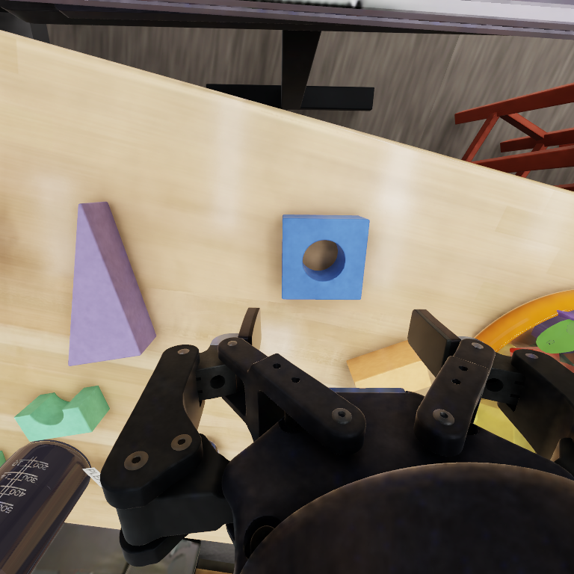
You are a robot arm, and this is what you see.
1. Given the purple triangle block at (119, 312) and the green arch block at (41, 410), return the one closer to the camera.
purple triangle block
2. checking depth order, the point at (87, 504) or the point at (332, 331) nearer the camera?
point at (332, 331)
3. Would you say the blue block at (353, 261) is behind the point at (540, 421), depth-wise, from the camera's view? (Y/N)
Y
